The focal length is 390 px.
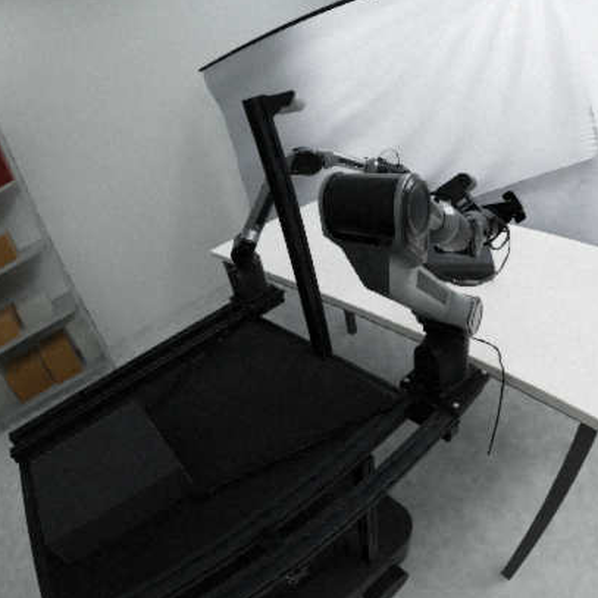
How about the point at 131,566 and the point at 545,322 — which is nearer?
the point at 131,566

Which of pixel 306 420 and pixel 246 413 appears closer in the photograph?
pixel 306 420

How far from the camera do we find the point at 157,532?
50.6 centimetres

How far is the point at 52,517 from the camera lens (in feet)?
1.527

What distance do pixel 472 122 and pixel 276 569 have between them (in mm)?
1508

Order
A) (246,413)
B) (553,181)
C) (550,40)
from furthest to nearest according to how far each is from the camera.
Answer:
(553,181) > (550,40) > (246,413)

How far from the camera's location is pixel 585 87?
0.904m

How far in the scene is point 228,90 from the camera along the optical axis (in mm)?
2291

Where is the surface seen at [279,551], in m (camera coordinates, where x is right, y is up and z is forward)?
(-0.011, -0.326, 0.438)

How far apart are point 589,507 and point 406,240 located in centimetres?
134.6

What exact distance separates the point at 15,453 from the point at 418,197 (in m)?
0.935

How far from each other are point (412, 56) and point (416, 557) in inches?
69.26

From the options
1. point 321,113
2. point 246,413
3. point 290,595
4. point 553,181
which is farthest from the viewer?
point 321,113

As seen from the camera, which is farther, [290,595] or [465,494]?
[465,494]

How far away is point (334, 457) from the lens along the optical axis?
56.4 cm

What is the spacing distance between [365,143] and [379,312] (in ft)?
3.824

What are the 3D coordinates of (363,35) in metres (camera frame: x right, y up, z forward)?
(0.329, 1.110, 1.415)

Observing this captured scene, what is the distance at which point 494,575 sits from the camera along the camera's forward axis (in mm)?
893

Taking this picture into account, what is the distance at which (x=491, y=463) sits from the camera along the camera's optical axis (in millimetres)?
1252

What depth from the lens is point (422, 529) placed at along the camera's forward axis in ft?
3.608

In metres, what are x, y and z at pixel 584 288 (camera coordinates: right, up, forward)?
(0.699, 0.041, 0.789)

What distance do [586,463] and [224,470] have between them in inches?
53.40

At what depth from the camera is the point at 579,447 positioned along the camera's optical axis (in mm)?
572
